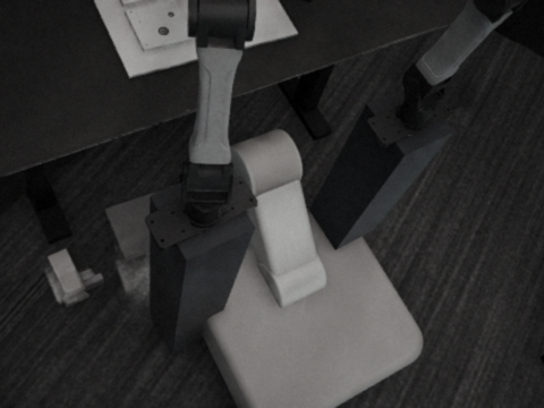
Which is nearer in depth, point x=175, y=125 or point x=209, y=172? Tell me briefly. That would be point x=209, y=172.
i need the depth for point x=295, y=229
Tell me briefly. That's 1.51 m.
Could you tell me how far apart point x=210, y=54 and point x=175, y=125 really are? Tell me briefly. My estimate is 1.21 m.
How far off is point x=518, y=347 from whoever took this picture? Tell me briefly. 1.88 m or so.
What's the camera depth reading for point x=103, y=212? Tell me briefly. Maybe 1.83 m.
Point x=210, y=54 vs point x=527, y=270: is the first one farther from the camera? no
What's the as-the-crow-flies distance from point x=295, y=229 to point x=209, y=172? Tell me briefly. My estimate is 0.59 m.
